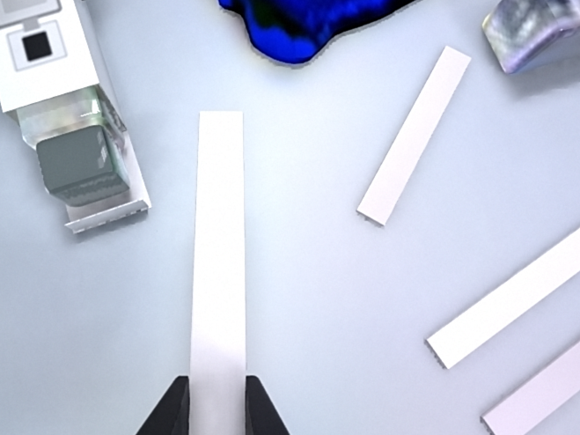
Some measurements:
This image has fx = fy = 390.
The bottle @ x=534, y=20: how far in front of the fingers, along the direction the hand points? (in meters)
0.134m
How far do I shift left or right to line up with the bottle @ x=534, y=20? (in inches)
6.1in to the right
